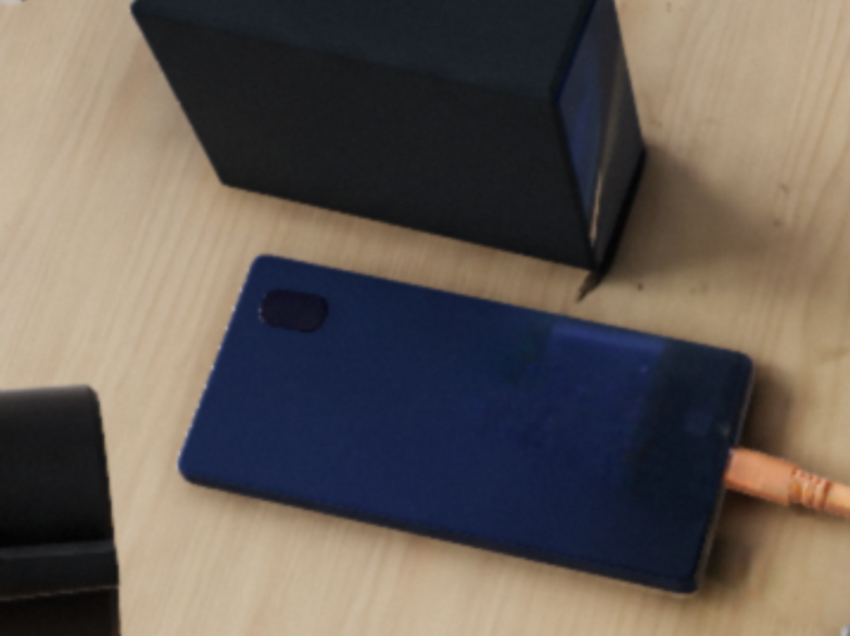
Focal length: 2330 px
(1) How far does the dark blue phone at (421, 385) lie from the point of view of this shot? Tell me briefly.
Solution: About 0.662 metres from the camera.
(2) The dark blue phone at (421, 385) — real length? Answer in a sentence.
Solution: My estimate is 0.153 metres.
